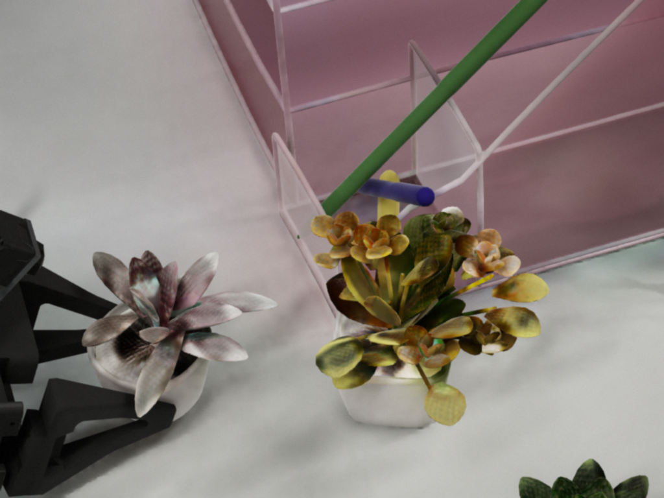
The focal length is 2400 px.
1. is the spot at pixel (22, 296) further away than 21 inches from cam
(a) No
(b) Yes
b
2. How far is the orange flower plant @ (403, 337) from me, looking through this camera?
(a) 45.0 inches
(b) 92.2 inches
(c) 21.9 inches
a
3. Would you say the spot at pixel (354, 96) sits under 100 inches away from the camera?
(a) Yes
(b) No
a
